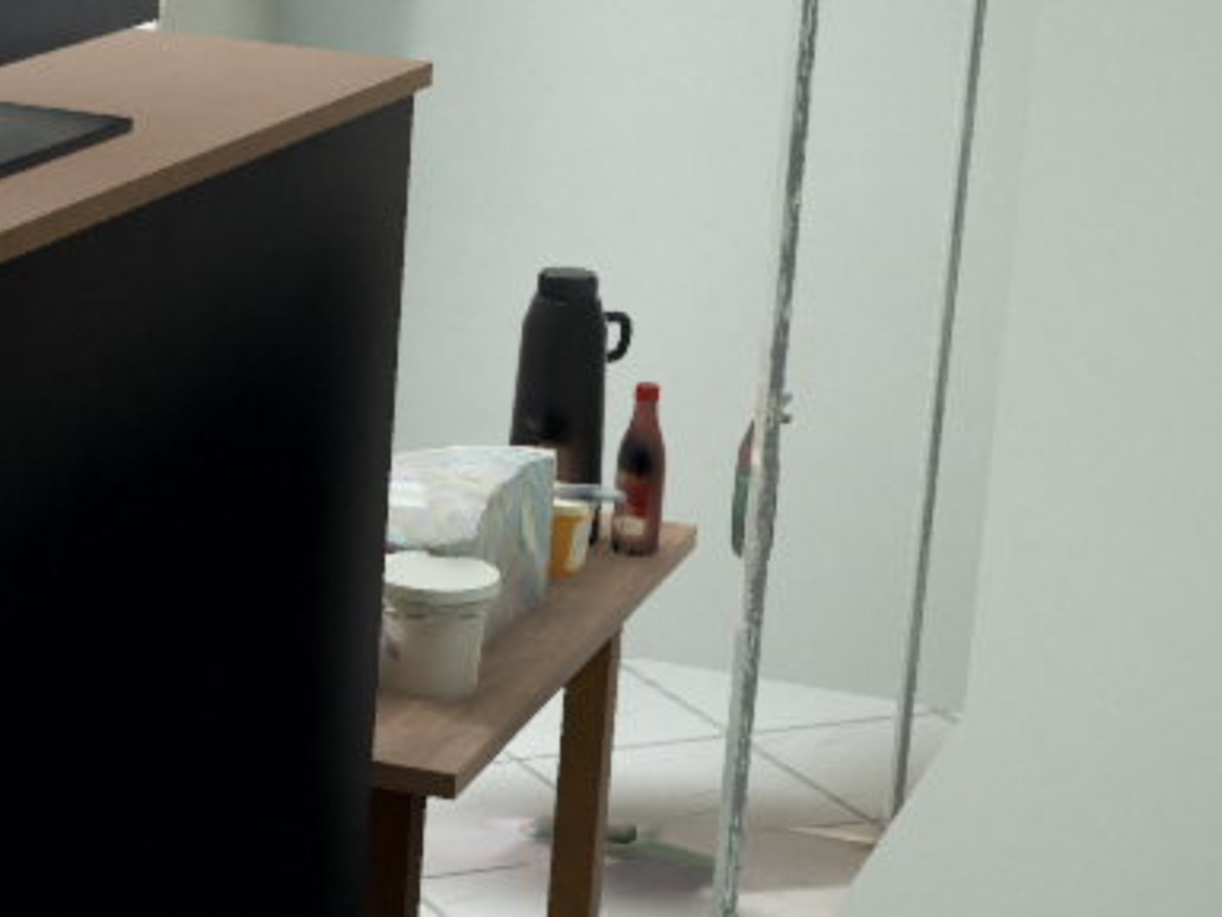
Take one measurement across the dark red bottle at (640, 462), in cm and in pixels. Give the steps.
True size ≈ 19.1 cm
Endpoints: (634, 556), (647, 382)
Apparent size = √((647 - 634)² + (556 - 382)²) = 174 px
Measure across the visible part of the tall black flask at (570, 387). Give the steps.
True size ≈ 9.8 cm
Endpoints: (515, 376), (604, 395)
Apparent size = √((604 - 515)² + (395 - 376)²) = 91 px
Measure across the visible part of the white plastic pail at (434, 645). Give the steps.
True size ≈ 9.4 cm
Endpoints: (433, 700), (436, 605)
Apparent size = √((436 - 433)² + (700 - 605)²) = 95 px
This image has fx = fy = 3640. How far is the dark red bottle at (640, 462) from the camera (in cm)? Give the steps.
Distance from the camera = focal length × true size / apparent size = 3640 × 19.1 / 174 = 399.6 cm
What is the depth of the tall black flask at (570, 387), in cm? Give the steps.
Distance from the camera = focal length × true size / apparent size = 3640 × 9.8 / 91 = 392.0 cm
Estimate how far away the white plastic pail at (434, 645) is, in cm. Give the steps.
Distance from the camera = focal length × true size / apparent size = 3640 × 9.4 / 95 = 360.2 cm
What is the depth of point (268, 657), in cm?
290.1
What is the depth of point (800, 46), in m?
4.093
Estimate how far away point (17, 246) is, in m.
2.308
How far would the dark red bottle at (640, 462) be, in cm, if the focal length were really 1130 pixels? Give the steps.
Distance from the camera = focal length × true size / apparent size = 1130 × 19.1 / 174 = 124.0 cm
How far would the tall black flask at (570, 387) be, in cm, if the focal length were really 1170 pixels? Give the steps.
Distance from the camera = focal length × true size / apparent size = 1170 × 9.8 / 91 = 126.0 cm
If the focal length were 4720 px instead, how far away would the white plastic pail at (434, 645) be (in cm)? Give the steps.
Distance from the camera = focal length × true size / apparent size = 4720 × 9.4 / 95 = 467.0 cm
